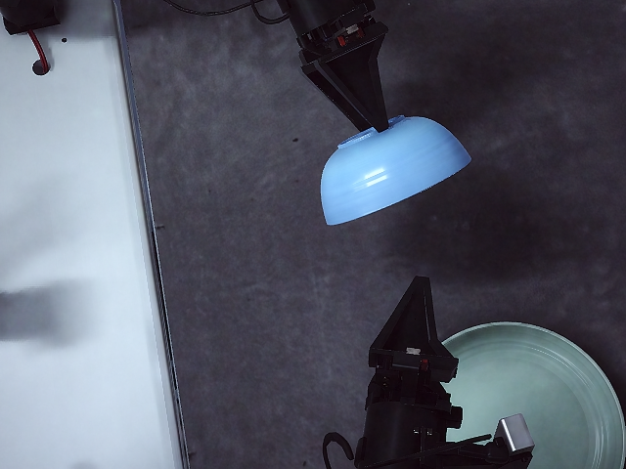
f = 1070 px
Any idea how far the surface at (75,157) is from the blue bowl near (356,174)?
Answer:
0.349 m
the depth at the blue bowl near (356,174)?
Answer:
0.863 m
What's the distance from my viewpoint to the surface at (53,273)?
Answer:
1.043 m
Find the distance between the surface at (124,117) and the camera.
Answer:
1.086 m
